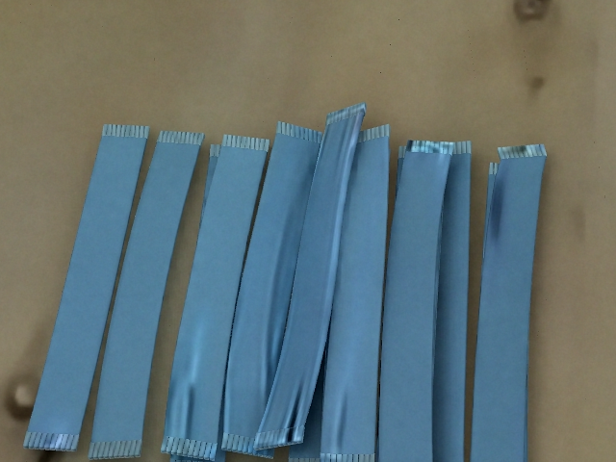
(1) 0.2 m — is the surface at x=460, y=433 closer than that to the camera? (yes/no)
Solution: no
(2) i need the depth for the surface at x=286, y=313
A rough figure will do.
Solution: 0.39 m
(3) Can you estimate how far the surface at x=460, y=433 is from the surface at x=305, y=446? A rough figure will do.
Solution: 0.03 m
(4) Range to the surface at x=305, y=446? A rough figure will do.
Solution: 0.37 m
(5) I want to know how far the surface at x=392, y=232 is from the camera. A rough figure will do.
Solution: 0.40 m
